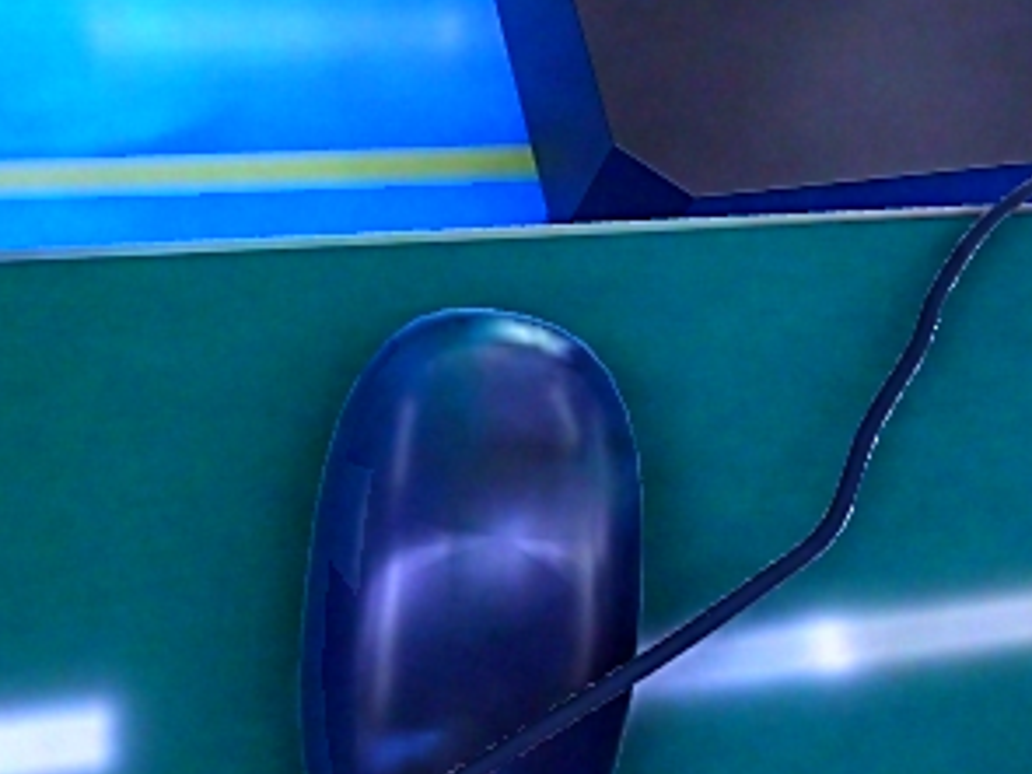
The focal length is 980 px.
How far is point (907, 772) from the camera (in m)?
0.207
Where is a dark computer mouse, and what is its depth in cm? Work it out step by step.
Pixel: (526, 579)
Edges: (305, 581), (642, 581)
Size in the image = 642 - 305 = 337 px
True size ≈ 6.3 cm
Distance = focal length · true size / size in the image = 980 · 6.3 / 337 = 18.3 cm
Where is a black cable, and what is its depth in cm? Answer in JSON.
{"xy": [722, 618], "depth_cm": 17.7}
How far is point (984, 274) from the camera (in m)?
0.256
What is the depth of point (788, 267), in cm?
24.7
